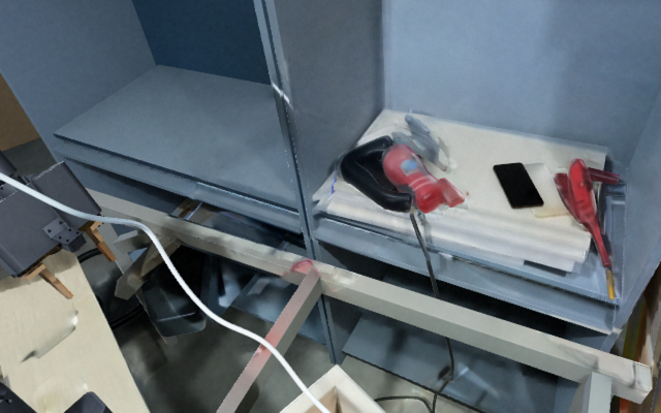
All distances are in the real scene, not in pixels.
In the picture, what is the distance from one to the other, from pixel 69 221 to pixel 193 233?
1.499 feet

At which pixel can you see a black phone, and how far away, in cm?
(512,181), 103.7 cm

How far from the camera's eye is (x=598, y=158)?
107.7 centimetres

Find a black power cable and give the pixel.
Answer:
[437, 293]

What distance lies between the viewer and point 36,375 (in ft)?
2.766

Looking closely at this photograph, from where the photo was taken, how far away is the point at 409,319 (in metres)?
0.917

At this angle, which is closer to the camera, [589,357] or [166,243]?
[589,357]

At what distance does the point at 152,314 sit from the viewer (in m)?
1.236

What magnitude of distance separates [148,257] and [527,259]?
90.4 centimetres

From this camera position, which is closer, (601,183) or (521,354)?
(521,354)

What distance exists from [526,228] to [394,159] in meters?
0.311

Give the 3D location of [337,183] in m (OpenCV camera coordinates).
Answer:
(0.016, -0.056, 1.134)

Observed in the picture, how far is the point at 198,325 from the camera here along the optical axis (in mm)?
1256

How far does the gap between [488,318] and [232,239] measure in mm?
577

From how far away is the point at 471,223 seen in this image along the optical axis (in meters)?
1.009

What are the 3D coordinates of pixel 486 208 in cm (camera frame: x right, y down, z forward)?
(33.3, 0.3, 99.6)

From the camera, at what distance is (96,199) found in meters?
1.251

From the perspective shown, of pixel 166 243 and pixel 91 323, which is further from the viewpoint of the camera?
pixel 166 243

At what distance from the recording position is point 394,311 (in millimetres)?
923
